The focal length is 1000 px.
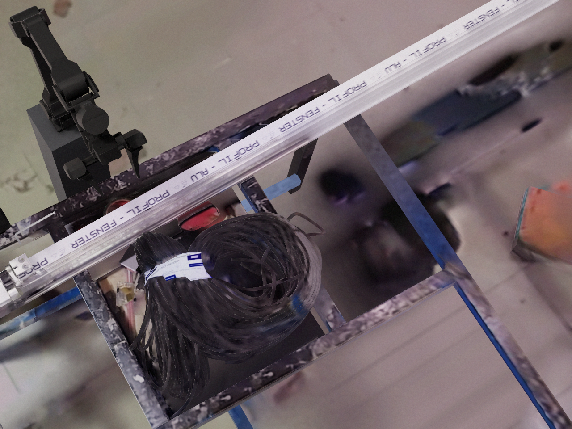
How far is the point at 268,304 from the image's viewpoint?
241.3 cm

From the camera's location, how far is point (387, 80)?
2.65 m

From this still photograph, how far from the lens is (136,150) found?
2.22 m

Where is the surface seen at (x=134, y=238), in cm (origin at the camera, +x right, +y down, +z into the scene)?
(-37.5, 6.0, 249.0)

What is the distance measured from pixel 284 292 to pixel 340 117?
0.49 metres

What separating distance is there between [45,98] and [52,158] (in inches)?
8.83

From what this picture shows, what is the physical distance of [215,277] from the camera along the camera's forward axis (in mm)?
2375

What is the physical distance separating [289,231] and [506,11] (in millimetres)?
884

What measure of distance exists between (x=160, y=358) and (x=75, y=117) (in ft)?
2.09

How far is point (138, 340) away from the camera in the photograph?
2.32 m

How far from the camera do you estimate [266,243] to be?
2505 mm

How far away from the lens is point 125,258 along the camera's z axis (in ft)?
8.31

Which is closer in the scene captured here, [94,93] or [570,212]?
[94,93]

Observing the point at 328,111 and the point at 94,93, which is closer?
the point at 94,93

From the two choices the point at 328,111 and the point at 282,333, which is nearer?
the point at 282,333

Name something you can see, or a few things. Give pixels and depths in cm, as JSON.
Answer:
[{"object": "crumpled translucent scrap", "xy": [123, 295], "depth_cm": 251.3}]

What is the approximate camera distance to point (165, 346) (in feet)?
7.65

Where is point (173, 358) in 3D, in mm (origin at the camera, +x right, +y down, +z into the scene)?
(-260, 333, 2327)
